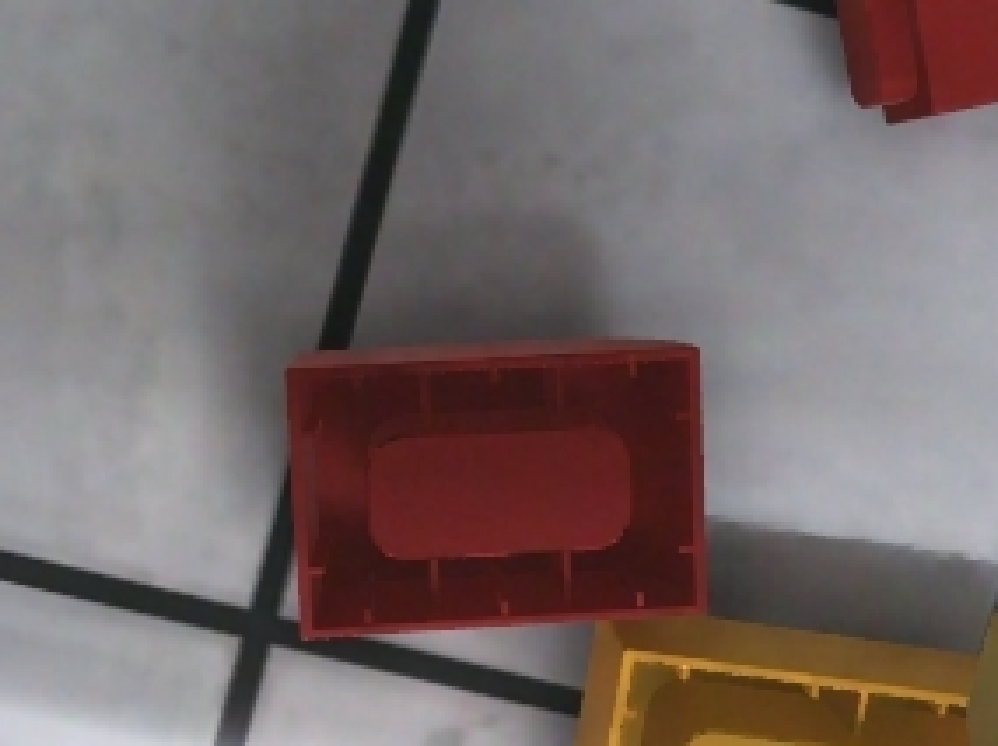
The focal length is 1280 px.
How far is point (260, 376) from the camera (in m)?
0.169
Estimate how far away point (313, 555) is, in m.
0.154
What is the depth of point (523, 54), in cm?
16.7
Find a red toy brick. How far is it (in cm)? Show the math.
Location: (562, 450)
Edges: (291, 496), (703, 472)
Size in the image = sqrt((703 - 291)^2 + (496 - 472)^2) = 413 px
Real size: about 4.8 cm
Distance = focal length * real size / size in the image = 1280 * 4.8 / 413 = 14.9 cm
